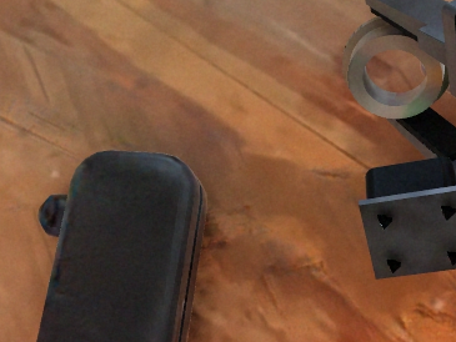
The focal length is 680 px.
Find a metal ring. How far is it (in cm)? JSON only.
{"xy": [356, 46], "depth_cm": 24.6}
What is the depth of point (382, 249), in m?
0.18
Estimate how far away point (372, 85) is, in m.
0.26
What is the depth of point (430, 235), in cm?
17.8
